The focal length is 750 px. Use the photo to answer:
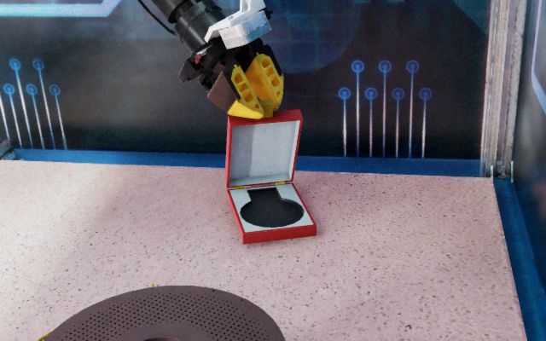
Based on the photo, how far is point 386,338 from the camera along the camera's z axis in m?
0.693

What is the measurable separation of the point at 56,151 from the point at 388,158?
50.8 cm

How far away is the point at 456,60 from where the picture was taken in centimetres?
99.6

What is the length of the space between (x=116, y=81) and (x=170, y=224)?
0.942ft

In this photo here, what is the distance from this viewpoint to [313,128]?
1.070m

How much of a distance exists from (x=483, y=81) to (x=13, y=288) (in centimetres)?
64.3

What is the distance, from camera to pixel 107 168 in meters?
1.057

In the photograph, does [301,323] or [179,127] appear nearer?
[301,323]

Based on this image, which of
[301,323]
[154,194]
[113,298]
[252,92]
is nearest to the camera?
[113,298]

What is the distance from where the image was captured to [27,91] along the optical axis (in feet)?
3.677

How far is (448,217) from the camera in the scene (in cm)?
89.2

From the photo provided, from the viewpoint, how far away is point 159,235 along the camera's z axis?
2.888 ft

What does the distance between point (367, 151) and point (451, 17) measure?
0.221 meters

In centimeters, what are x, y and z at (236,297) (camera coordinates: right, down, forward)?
(-3.1, 11.0, 64.3)

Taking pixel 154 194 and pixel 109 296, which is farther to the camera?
pixel 154 194

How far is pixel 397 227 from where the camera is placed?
87.6cm

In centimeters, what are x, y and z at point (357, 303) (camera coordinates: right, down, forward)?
(8.3, 13.2, 74.3)

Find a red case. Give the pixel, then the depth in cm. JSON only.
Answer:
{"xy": [248, 143], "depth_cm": 90.8}
